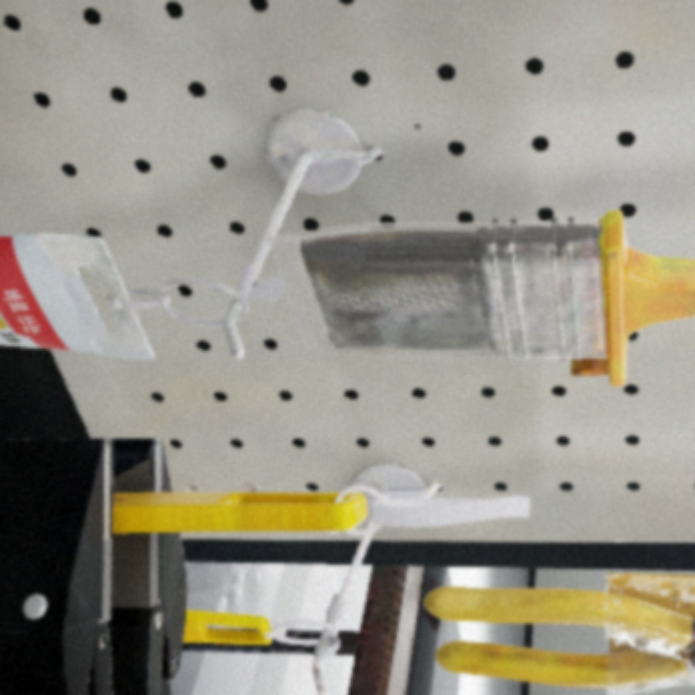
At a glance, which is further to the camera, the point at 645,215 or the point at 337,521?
the point at 645,215

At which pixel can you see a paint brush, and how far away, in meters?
(389, 299), 0.329 meters

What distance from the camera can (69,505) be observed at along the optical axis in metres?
0.231

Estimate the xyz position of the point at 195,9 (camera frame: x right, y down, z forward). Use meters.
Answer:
(-0.050, -0.111, 0.376)

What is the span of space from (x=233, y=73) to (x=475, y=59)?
8.3 cm

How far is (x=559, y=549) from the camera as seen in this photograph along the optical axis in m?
0.581

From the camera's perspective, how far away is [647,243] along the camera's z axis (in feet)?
1.331

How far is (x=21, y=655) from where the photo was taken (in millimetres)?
221

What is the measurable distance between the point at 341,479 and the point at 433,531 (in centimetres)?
5.2

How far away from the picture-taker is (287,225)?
0.428 m

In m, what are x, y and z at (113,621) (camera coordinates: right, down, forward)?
(-0.053, 0.062, 0.262)

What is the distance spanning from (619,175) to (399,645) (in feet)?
3.959

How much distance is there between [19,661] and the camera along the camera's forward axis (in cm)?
22.1

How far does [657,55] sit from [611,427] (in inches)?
6.63

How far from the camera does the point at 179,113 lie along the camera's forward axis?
1.324ft

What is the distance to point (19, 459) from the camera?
0.240 metres

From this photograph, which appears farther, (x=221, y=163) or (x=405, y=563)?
(x=405, y=563)

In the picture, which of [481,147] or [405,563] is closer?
[481,147]
